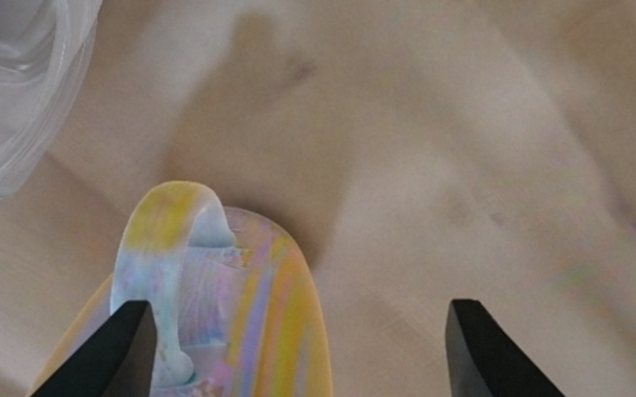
The spot at (304,372) is at a depth of 16 centimetres.
Of the spot at (1,305) and the spot at (357,30), the one farther from the camera is the spot at (1,305).
The Euclidean distance from the spot at (1,305) to the spot at (304,372) measures 16 centimetres.
As for the spot at (629,238) and the spot at (261,296), the farther away is the spot at (629,238).
